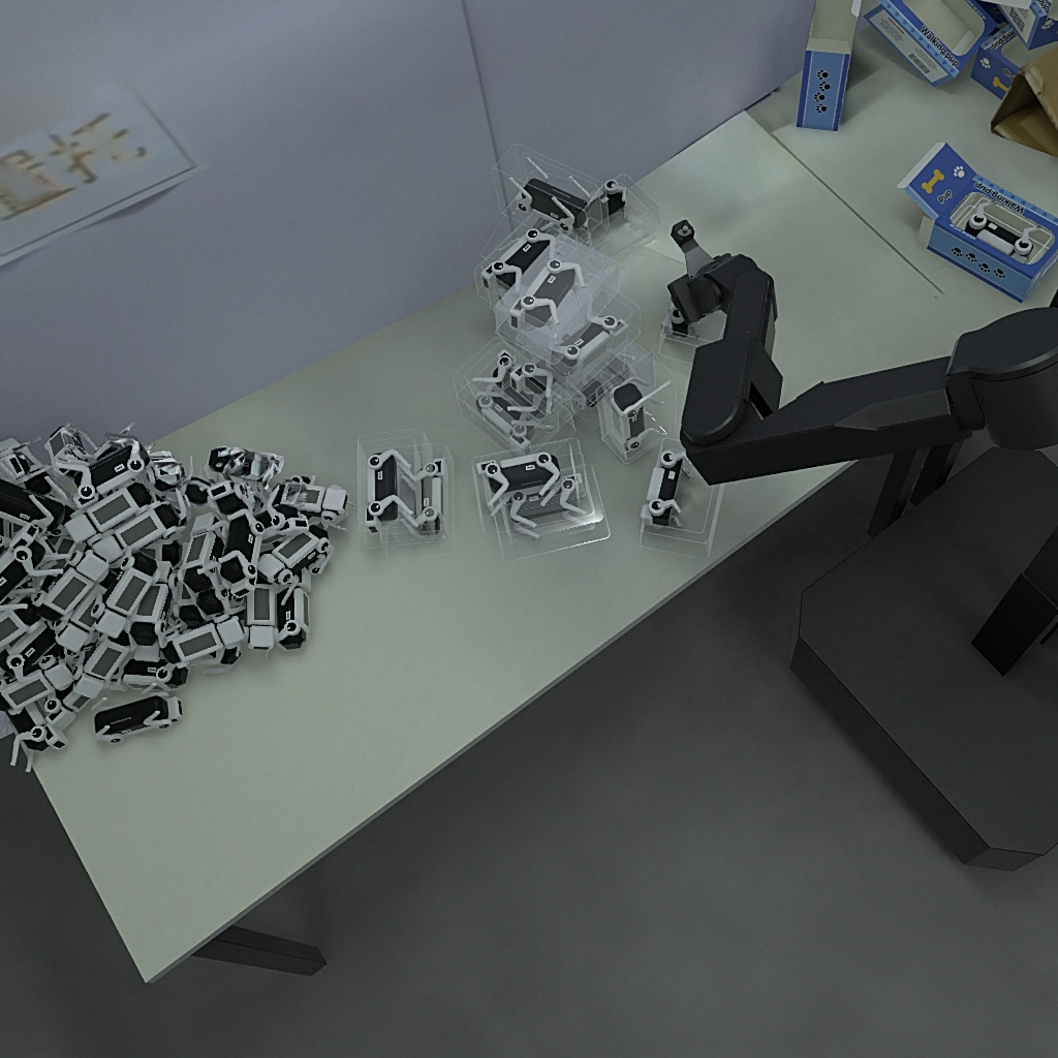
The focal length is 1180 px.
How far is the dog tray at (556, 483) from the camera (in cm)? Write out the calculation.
True size ≈ 16.2 cm
Opposite edges: (476, 496), (586, 475)
Apparent size = √((586 - 476)² + (496 - 475)²) = 112 px
Depth = focal length × true size / apparent size = 1180 × 16.2 / 112 = 170.7 cm
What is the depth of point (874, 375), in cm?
134.3
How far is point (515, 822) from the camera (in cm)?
235.6
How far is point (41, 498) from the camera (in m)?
1.620
